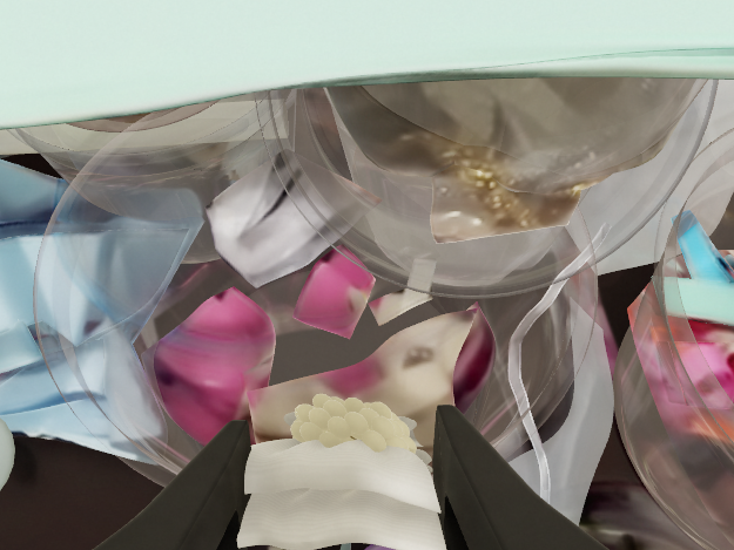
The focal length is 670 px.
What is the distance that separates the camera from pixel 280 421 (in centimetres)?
21.3

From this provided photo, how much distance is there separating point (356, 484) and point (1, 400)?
18.6 centimetres

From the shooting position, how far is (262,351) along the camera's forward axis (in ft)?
0.796

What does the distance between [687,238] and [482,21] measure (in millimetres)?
165

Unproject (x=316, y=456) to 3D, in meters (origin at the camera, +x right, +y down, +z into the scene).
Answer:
(-0.008, 0.030, 0.110)

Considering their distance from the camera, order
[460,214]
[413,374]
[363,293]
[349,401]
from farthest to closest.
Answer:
[363,293], [413,374], [460,214], [349,401]

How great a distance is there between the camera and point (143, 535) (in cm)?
7.6

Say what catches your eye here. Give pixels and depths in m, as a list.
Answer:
- white pearl trimmed bow [389, 481]: 0.107 m
- small pink scrap [342, 294]: 0.261 m
- clear tub [459, 257]: 0.202 m

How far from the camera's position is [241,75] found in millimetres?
105

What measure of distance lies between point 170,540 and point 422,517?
0.046 metres

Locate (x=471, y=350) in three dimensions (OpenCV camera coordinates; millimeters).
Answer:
(38, 27, 242)

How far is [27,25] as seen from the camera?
11.6 cm

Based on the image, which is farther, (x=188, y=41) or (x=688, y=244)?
(x=688, y=244)

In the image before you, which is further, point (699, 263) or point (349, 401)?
point (699, 263)

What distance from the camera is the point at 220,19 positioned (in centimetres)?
11.0

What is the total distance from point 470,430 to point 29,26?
10.0cm

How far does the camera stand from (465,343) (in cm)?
24.3

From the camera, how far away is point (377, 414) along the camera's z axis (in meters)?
0.127
